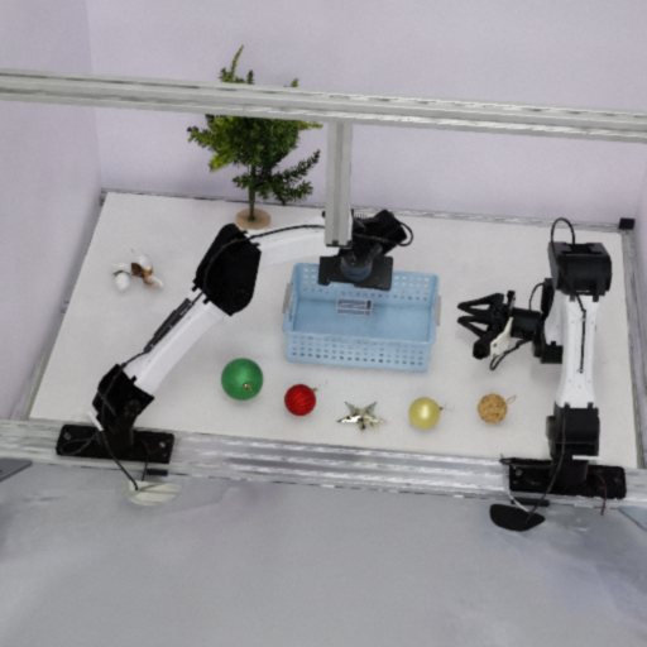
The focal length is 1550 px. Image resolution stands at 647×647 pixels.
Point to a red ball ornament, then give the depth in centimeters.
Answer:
(297, 394), 280.4 centimeters

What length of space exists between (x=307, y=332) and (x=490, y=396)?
36.0cm

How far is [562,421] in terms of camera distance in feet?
8.567

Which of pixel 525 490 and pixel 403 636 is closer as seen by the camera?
pixel 403 636

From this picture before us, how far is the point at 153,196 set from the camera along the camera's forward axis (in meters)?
3.340

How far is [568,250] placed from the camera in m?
2.626

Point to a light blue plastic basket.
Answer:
(321,324)

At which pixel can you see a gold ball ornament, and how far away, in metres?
(418, 410), 2.787 metres

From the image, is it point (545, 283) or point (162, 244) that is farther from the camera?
point (162, 244)

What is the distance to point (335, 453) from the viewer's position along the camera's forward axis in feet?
9.025

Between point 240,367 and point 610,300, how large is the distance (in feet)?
2.615

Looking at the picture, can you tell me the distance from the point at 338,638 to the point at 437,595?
18.7 cm

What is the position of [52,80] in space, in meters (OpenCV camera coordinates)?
(-0.336, -0.302, 1.919)

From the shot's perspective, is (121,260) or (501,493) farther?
(121,260)

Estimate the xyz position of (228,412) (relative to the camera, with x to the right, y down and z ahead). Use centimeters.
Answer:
(-17.5, 16.4, 284.1)

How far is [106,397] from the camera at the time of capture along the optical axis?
266.2 centimetres

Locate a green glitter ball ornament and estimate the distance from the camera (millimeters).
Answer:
[241, 370], 2818 millimeters

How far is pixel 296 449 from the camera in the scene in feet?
9.077

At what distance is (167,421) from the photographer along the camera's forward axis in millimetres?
2819

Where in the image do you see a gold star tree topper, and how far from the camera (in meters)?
[367, 417], 2.831 meters

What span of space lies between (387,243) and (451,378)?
30.6cm

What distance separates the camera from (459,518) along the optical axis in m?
2.660
